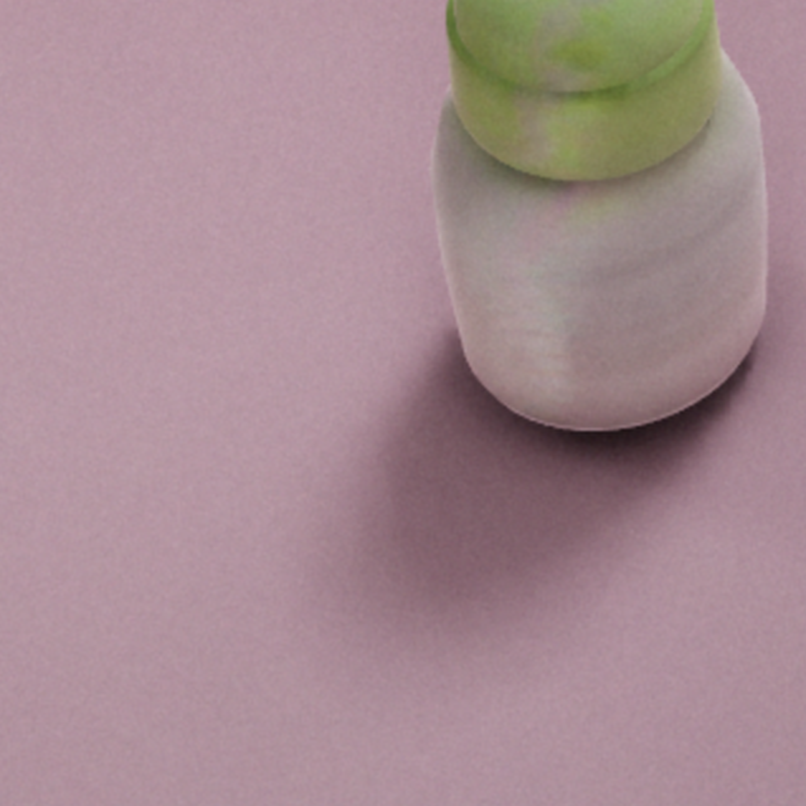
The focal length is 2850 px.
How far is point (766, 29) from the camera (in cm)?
54.2
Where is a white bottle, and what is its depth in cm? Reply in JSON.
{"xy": [632, 310], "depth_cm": 45.8}
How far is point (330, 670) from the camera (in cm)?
46.4
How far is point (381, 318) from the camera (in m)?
0.51
